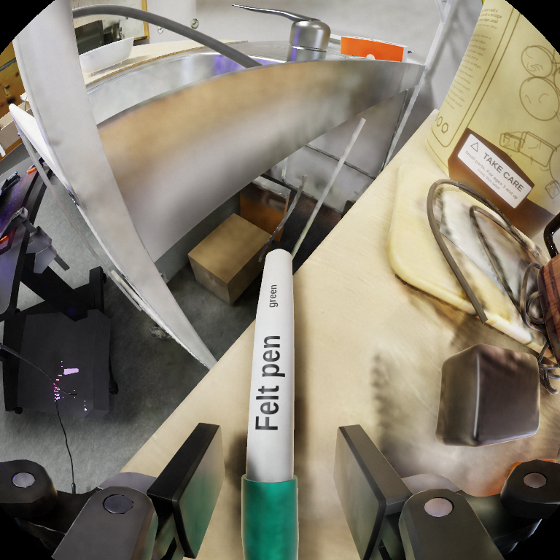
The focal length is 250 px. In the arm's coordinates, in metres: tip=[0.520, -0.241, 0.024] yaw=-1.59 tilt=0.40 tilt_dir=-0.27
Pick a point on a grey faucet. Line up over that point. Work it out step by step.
Grey faucet: pixel (178, 27)
Spot straight below the gripper: (276, 448)
Offset right in the image ≈ -0.096 m
Offset up in the image ≈ 0.267 m
Image right, in the arm's axes = (cos(yaw), sin(yaw)) = (cos(-1.59), sin(-1.59)) = (-0.019, -1.000)
Image up, in the arm's axes = (-sin(yaw), cos(yaw)) = (1.000, -0.019)
Move = offset right × image right + offset up × image up = -0.096 × (-0.019, -1.000) + 0.267 × (1.000, -0.019) = (0.269, 0.091) m
Goal = tip + move = (0.520, -0.241) + (0.269, 0.091) = (0.789, -0.150) m
Length of the move = √(0.269² + 0.091²) = 0.284 m
Lined up before the move (within 0.02 m)? 0.284 ≥ 0.02, so no
